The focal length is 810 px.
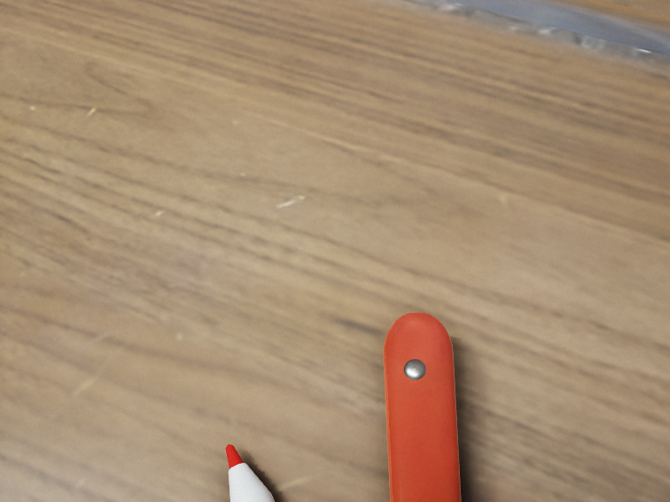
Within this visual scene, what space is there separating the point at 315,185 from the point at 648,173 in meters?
0.104

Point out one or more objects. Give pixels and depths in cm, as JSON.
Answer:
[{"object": "knife", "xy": [420, 338], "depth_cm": 20.6}]

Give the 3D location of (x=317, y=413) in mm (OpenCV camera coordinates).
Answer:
(-5, 45, 221)

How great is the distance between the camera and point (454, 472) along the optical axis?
0.190 meters

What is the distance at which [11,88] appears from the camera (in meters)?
0.293

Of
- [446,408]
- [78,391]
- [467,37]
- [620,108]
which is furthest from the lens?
[467,37]

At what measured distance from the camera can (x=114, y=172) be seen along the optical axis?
0.884 feet

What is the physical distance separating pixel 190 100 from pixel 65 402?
0.112m

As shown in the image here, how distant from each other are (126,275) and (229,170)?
0.158 feet

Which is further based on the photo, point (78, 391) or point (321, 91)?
point (321, 91)

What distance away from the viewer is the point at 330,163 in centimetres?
26.3

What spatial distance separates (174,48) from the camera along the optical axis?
0.970 ft

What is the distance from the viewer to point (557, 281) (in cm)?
23.5

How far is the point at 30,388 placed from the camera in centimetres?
23.3

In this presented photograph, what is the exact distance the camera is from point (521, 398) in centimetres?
21.8

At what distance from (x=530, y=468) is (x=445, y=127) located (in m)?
0.114

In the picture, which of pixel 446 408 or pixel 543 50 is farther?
pixel 543 50

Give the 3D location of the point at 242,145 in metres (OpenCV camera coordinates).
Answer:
(-0.031, -0.035, 0.270)
